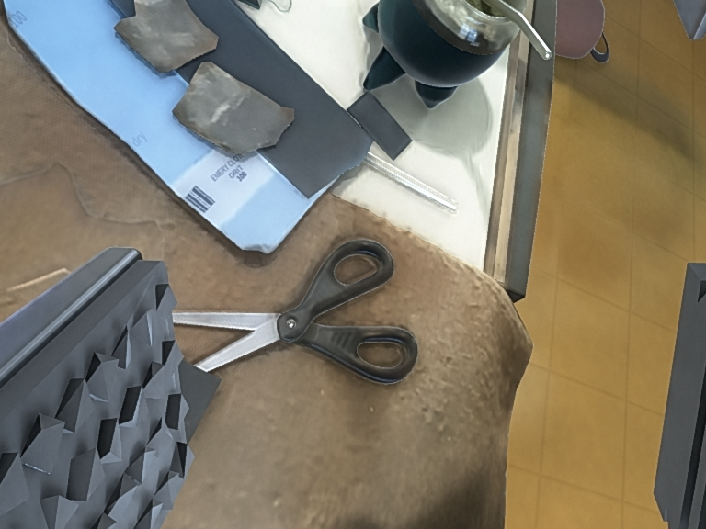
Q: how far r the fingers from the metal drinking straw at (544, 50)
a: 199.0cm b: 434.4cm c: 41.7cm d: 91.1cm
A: c
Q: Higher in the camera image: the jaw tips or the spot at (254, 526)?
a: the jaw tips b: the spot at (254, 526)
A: a
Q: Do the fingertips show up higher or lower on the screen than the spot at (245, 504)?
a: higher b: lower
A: a
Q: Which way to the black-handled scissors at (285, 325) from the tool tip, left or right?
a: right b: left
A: b
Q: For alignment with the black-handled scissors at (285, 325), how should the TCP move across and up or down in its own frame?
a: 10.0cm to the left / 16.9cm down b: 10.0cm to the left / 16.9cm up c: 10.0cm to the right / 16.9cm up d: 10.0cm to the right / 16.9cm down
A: a
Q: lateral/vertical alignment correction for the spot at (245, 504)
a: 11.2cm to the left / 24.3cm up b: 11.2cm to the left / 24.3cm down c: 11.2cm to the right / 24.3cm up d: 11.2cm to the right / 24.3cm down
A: b
